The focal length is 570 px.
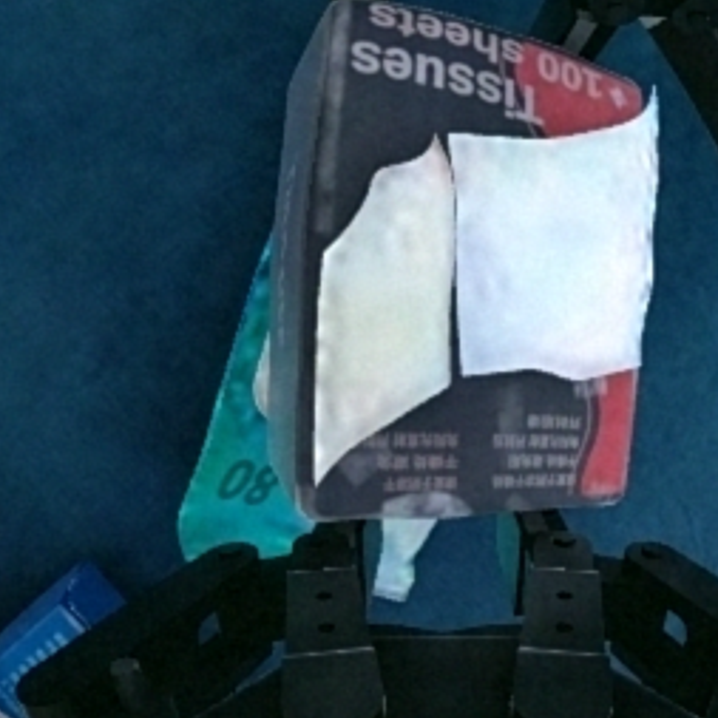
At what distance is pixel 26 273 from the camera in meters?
0.193

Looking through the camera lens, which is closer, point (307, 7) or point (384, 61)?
point (384, 61)

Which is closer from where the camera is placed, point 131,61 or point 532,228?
point 532,228

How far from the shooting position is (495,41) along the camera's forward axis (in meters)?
0.115

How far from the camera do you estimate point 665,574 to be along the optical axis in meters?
0.089

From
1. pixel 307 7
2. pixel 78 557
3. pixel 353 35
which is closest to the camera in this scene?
pixel 353 35

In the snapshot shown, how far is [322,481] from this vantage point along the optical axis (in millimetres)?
109

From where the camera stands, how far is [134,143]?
8.05 inches

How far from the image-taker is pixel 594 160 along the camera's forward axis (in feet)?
0.389

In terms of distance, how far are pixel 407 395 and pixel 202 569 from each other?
52mm

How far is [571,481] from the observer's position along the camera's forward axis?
0.126 meters

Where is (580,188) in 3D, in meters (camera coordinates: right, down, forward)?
(0.047, -0.040, 0.118)

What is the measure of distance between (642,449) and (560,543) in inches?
7.79

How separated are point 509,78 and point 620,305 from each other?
0.059 metres

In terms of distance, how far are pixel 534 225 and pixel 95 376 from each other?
0.163 metres

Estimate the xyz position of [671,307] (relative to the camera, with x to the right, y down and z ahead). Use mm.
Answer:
(166, -35, 275)

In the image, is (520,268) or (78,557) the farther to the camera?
(78,557)

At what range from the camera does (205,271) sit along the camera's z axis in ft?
0.695

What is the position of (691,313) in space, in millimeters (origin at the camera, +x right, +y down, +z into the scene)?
(182, -34, 280)

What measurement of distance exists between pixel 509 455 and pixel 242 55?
0.197 meters

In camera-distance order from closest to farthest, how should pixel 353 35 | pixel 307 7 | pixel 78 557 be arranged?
pixel 353 35
pixel 78 557
pixel 307 7

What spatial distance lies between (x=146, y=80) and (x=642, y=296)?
0.200m

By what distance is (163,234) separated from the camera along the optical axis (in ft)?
0.681
